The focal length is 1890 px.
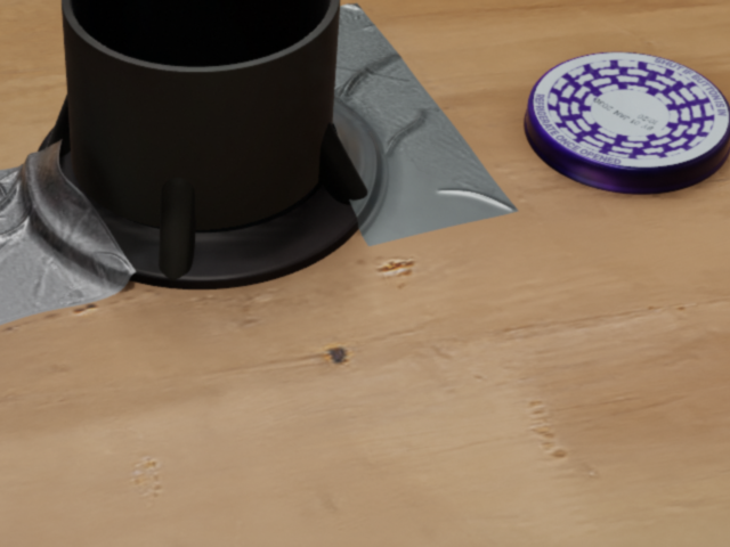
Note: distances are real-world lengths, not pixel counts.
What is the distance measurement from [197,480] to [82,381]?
49 mm

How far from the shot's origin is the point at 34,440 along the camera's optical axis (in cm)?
49.4

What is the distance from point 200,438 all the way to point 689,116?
0.201m

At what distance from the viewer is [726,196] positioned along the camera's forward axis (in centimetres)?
58.1

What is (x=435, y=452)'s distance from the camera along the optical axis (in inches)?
19.46

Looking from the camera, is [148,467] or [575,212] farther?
[575,212]

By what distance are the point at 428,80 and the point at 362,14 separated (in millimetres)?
45

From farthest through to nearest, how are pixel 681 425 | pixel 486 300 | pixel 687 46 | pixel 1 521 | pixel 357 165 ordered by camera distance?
1. pixel 687 46
2. pixel 357 165
3. pixel 486 300
4. pixel 681 425
5. pixel 1 521

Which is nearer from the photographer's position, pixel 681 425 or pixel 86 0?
pixel 681 425

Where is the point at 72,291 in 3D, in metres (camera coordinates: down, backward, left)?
(0.005, -0.539, 0.084)

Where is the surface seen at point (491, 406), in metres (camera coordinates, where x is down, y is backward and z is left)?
(0.036, -0.508, -0.034)

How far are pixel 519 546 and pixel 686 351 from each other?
0.089 m

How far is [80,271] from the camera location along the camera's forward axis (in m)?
0.544

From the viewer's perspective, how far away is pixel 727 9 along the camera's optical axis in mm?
662

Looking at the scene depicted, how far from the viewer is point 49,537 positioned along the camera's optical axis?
1.539ft

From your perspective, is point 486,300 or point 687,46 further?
point 687,46

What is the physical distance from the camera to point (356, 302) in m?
0.539

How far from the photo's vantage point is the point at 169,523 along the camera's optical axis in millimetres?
473

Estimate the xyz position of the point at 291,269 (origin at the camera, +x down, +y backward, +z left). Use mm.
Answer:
(-1, -546, 21)

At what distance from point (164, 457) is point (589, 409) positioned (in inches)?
4.50

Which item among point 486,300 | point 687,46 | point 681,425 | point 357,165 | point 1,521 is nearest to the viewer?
point 1,521

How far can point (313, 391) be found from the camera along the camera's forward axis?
511mm

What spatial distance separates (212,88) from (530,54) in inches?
6.33
